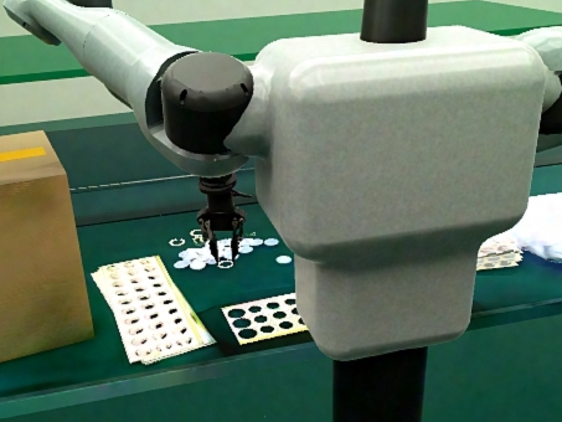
Q1. Does the gap between the lens and the white holed sheet at <268, 322> exceed 90 cm?
A1. Yes.

Q2. How far back from the lens is the white perforated sheet at <190, 334>?
A2. 113.6 cm.

Q3. Which of the spot at <302, 188> and the spot at <165, 296> is at the front, depth-wise?
A3. The spot at <302, 188>.

Q4. Which is closest to the camera between the spot at <459, 226> and the spot at <51, 194>?
A4. The spot at <459, 226>.

Q5. Along the viewing direction, how far away is the spot at <405, 11>?
A5. 73.2 cm.

Q6. distance from camera to the spot at <315, 109>?
A6. 66.7 cm.

